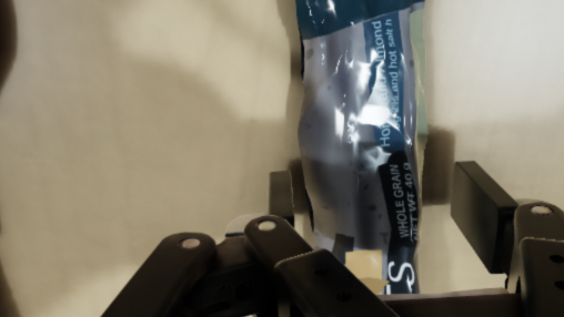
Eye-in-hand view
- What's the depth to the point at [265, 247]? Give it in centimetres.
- approximately 11.3 cm
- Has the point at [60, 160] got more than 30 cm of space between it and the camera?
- nope
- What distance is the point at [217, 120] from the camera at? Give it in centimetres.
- approximately 16.8 cm
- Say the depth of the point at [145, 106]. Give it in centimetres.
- approximately 16.6 cm
